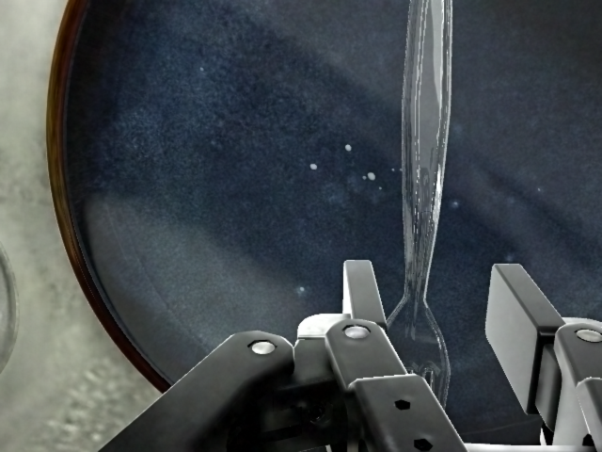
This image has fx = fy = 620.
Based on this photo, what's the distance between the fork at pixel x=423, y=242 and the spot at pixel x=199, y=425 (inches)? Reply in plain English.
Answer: Measured point to point, the fork at pixel x=423, y=242 and the spot at pixel x=199, y=425 are 4.3 inches apart.
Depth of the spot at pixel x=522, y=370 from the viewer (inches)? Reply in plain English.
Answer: In camera coordinates, the spot at pixel x=522, y=370 has a depth of 5.4 inches.
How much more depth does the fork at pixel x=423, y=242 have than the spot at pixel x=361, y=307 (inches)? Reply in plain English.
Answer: In this image, the fork at pixel x=423, y=242 is behind the spot at pixel x=361, y=307 by roughly 2.0 inches.
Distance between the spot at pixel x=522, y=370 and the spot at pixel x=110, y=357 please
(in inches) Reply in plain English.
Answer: The distance of the spot at pixel x=522, y=370 from the spot at pixel x=110, y=357 is about 6.2 inches.
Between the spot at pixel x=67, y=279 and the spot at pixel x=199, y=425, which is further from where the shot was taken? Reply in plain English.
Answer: Comparing how far the spot at pixel x=199, y=425 and the spot at pixel x=67, y=279 are from the camera, the farther is the spot at pixel x=67, y=279.
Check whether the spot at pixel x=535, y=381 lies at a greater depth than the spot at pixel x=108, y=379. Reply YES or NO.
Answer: NO.
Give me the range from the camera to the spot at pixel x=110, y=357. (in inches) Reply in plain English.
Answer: Measured from the camera, the spot at pixel x=110, y=357 is 9.3 inches away.
